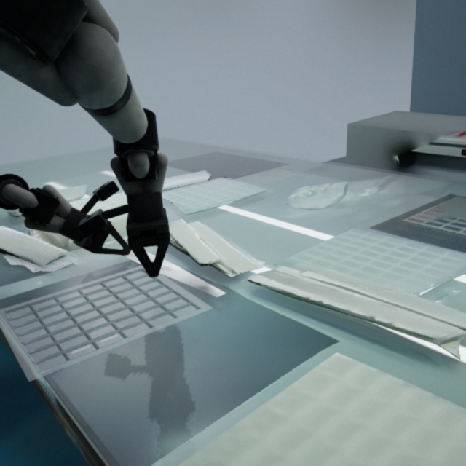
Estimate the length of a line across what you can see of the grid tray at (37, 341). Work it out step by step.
Actual span ~ 27.3 cm
Edge pixels: (11, 347), (173, 282)
Span in pixels = sqrt((173 - 11)**2 + (347 - 282)**2) = 175 px
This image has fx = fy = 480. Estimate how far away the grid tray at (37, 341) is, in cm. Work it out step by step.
Depth = focal length * actual span / span in pixels = 480 * 27.3 / 175 = 74.9 cm
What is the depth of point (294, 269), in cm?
87.0
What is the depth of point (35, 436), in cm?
158.9
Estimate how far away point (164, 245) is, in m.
0.783
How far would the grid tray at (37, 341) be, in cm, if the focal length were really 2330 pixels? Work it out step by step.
Depth = focal length * actual span / span in pixels = 2330 * 27.3 / 175 = 363.5 cm
